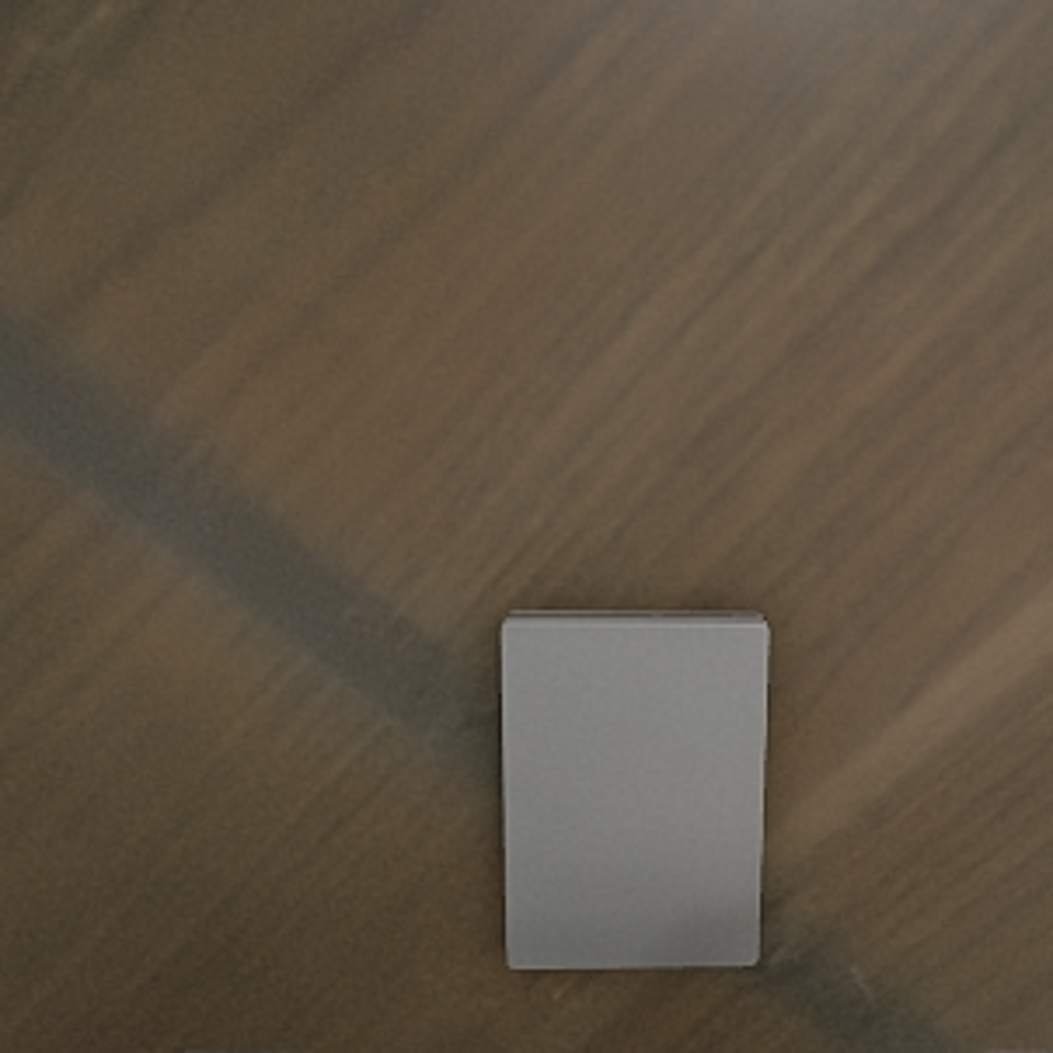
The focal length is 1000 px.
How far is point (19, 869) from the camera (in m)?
0.217
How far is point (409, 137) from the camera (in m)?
0.169
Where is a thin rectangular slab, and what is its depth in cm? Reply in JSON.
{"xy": [674, 845], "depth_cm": 20.5}
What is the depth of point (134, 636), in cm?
19.9
